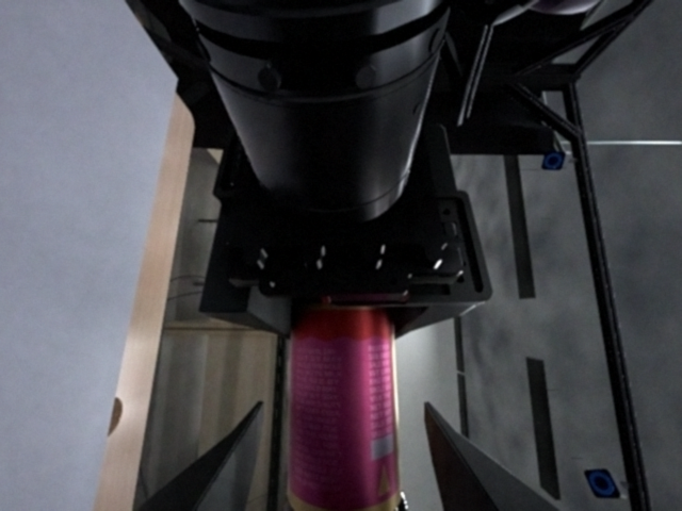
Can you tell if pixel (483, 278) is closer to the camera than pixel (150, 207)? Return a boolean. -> true
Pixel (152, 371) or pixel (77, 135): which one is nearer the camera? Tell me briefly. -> Pixel (152, 371) and pixel (77, 135) differ in depth, and the closer of them is pixel (77, 135).
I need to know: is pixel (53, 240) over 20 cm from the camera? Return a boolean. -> true
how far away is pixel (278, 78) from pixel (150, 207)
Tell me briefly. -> Taking depth into account, pixel (150, 207) and pixel (278, 78) are 47.1 cm apart.
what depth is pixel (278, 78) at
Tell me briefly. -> The depth of pixel (278, 78) is 5.1 cm.
